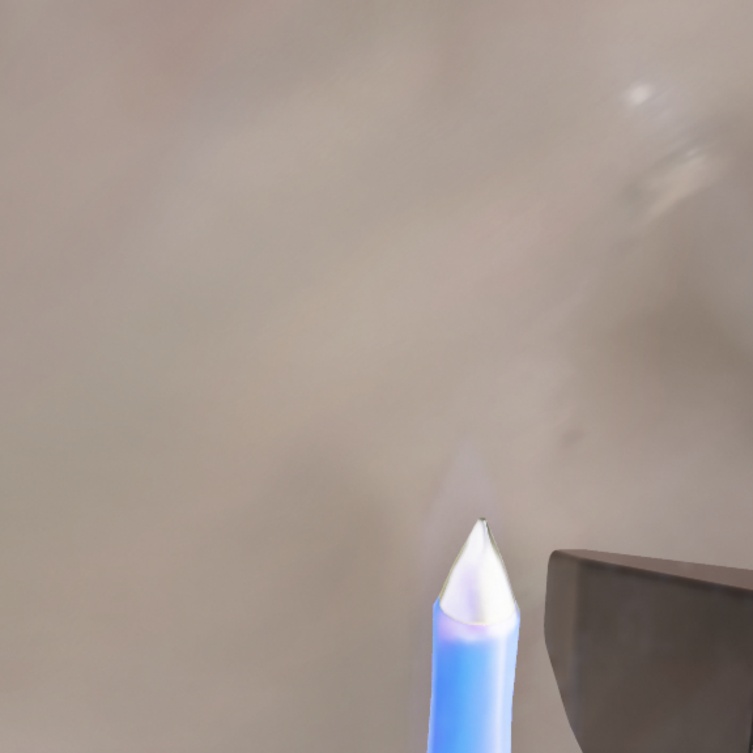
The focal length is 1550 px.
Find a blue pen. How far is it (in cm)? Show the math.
Pixel: (484, 685)
Opposite edges: (432, 634), (517, 637)
Apparent size = √((517 - 432)² + (637 - 634)²) = 85 px
True size ≈ 1.3 cm
Distance = focal length · true size / apparent size = 1550 · 1.3 / 85 = 23.7 cm
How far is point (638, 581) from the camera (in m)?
0.135
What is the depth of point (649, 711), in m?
0.133
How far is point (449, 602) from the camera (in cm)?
23.7
